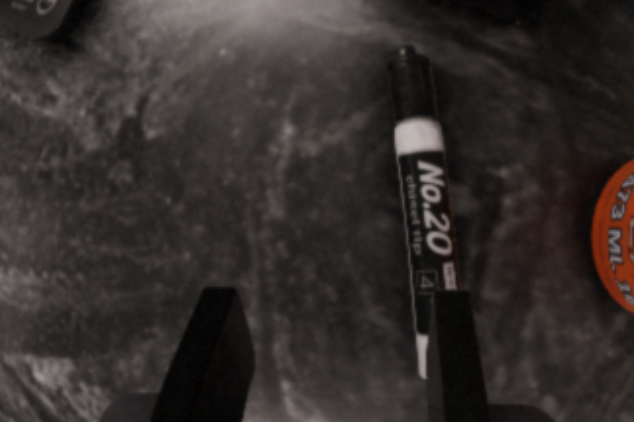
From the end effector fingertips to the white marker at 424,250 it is 0.06 m.
